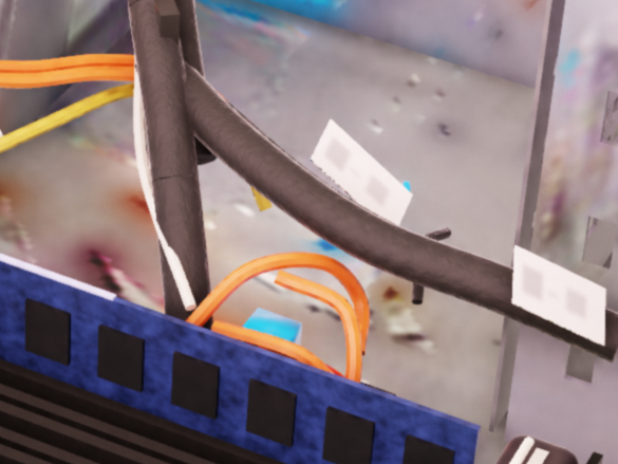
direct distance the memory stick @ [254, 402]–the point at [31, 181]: 130mm
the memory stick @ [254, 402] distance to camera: 524mm
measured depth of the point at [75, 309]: 533mm
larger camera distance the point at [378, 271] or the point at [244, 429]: The point at [378, 271]
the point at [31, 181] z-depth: 633mm
